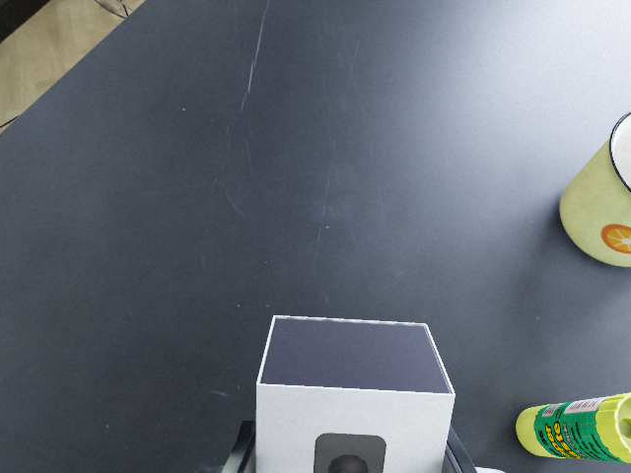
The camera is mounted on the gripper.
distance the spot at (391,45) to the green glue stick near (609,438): 38.3 centimetres.
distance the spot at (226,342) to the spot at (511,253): 23.2 centimetres.
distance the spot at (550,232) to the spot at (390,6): 29.0 centimetres.
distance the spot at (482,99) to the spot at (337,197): 17.6 centimetres.
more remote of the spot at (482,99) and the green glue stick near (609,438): The spot at (482,99).
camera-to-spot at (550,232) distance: 35.5 centimetres.
